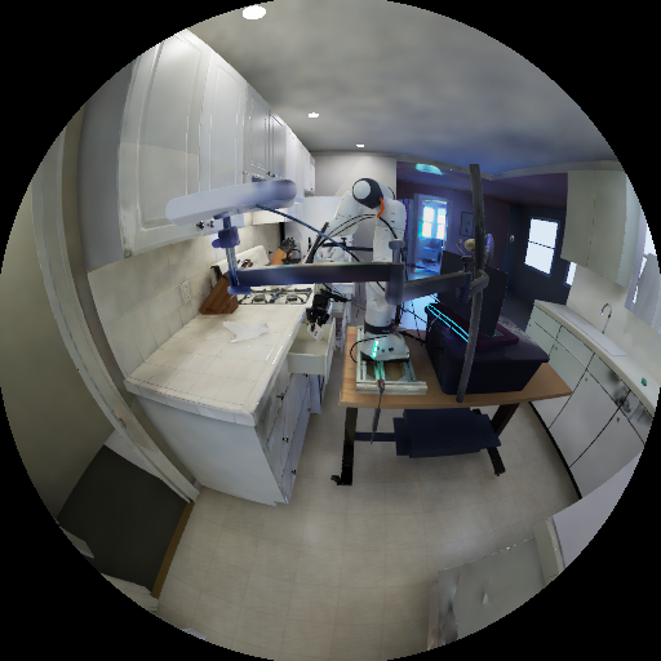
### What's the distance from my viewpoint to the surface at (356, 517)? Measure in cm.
Around 100.3 cm.

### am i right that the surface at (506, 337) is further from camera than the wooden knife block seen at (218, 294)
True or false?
False.

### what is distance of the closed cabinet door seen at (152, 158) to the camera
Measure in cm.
Around 39.3 cm.

